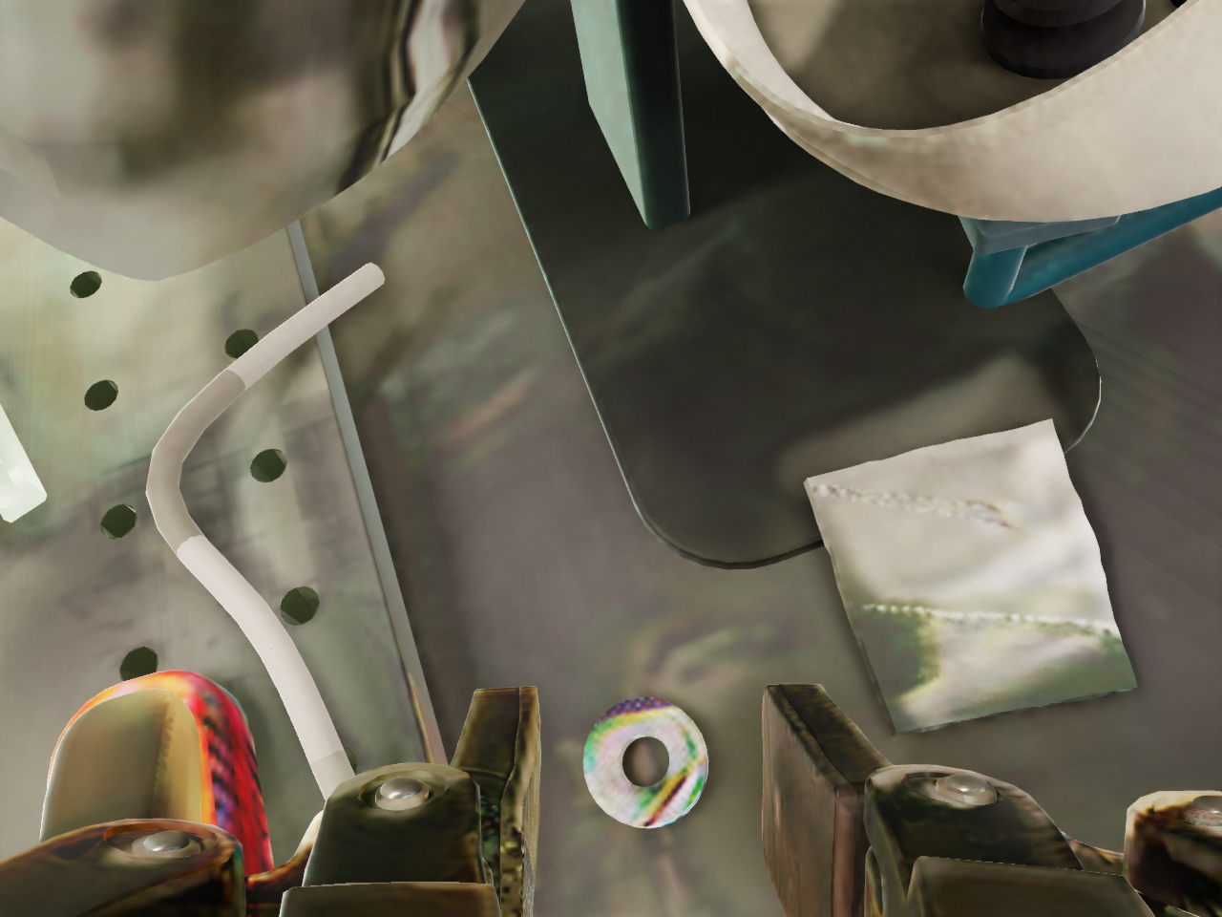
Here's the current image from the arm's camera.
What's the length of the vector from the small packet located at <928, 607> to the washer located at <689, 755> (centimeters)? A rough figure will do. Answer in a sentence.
The direct distance between the small packet located at <928, 607> and the washer located at <689, 755> works out to 4 cm.
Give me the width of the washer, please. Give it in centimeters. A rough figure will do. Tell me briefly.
The washer measures 2 cm across.
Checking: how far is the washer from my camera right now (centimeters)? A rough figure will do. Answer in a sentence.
The estimated depth of the washer from the camera is 16 cm.
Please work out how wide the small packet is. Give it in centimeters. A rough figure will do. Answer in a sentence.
The real width of the small packet is roughly 4 cm.
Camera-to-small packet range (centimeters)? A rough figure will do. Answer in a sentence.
Relative to the camera, the small packet sits at a depth of 16 cm.
